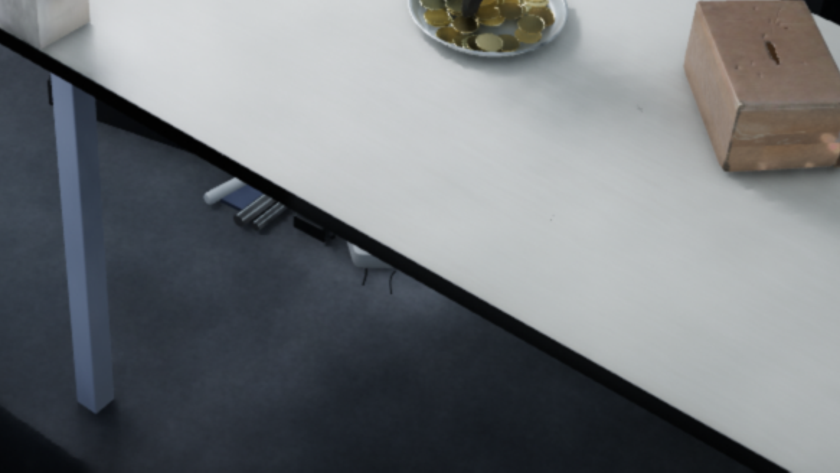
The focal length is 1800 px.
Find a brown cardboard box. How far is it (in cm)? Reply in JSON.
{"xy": [806, 110], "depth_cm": 200.2}
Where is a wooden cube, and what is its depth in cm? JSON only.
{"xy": [48, 25], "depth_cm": 215.9}
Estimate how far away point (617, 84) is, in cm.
217.5
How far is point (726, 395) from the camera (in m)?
1.794
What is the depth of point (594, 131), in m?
2.103
